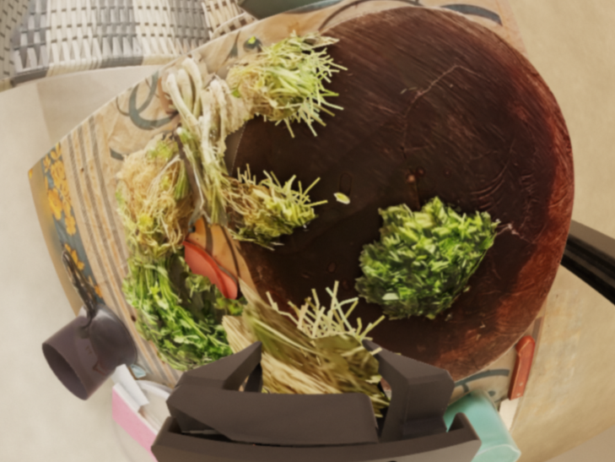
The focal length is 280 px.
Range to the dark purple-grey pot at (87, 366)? About 0.320 m
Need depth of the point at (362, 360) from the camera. About 0.123 m
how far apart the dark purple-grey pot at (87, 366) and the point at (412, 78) About 0.573 m
